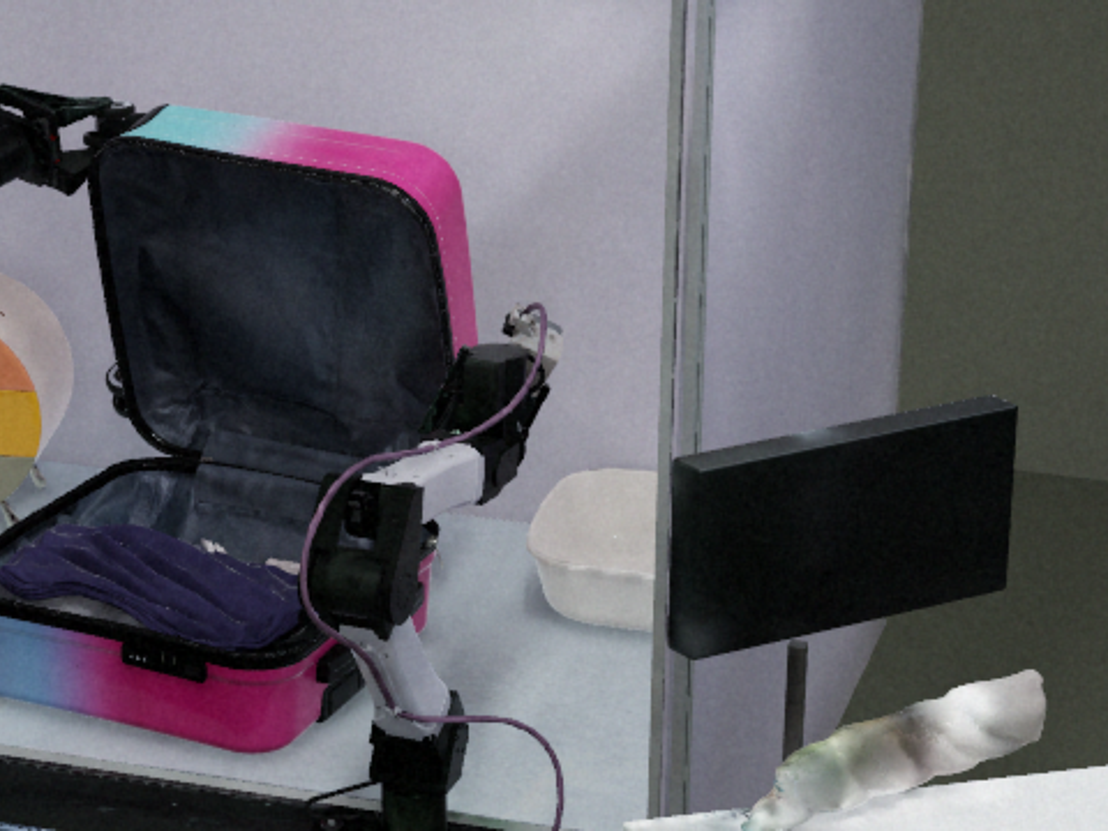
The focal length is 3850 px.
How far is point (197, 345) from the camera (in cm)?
430.0
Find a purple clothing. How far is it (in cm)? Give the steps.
Location: (144, 566)
Edge pixels: (21, 547), (297, 616)
Apparent size = sqrt((297 - 21)^2 + (616 - 547)^2) = 284 px
Real size: about 30.6 cm
Depth = focal length * real size / apparent size = 3850 * 30.6 / 284 = 414.8 cm
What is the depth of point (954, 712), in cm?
294.2
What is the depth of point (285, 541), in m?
4.232
